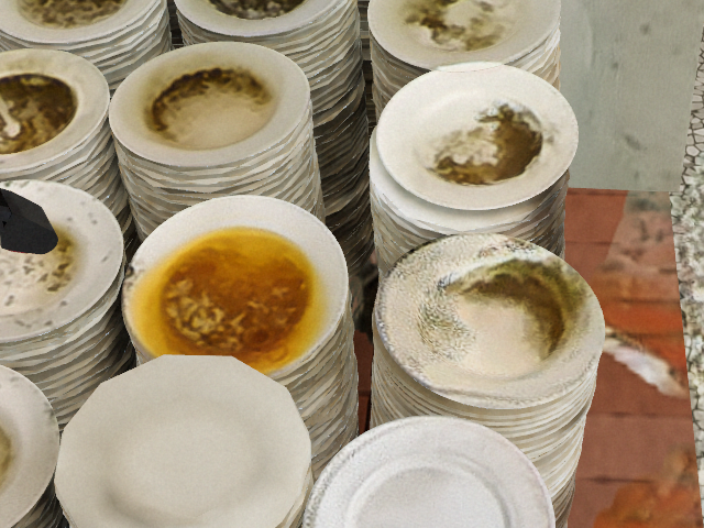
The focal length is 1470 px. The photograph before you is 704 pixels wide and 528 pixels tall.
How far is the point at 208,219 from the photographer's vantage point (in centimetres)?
159.4

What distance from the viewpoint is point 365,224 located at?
85.24 inches

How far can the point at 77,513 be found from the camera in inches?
52.51

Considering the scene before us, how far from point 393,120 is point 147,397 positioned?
466 millimetres

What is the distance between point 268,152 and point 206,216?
0.391ft

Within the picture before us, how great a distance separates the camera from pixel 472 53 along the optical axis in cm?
174.8

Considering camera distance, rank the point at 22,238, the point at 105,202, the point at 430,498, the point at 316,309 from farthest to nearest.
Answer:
the point at 105,202
the point at 316,309
the point at 430,498
the point at 22,238

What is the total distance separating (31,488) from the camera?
4.589ft

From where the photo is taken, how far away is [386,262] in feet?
5.699

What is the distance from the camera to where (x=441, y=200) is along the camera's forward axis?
5.266 ft

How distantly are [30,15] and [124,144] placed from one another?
313mm

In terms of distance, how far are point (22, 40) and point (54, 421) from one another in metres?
0.589

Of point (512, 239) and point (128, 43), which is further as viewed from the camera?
point (128, 43)

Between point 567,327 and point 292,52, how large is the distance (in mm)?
538

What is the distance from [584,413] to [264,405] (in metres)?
0.348

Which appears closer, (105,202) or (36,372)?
(36,372)

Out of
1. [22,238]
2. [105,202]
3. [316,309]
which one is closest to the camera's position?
[22,238]

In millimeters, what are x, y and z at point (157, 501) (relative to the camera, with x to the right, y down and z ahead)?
(-179, 219, 1363)

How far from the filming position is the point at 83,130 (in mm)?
1707

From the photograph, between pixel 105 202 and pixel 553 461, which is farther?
pixel 105 202

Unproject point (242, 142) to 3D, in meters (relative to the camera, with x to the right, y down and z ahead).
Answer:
(-0.124, -0.138, 1.672)

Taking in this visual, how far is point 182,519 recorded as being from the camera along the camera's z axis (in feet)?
4.417

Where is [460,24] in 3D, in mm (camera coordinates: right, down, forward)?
(133, -294, 1805)
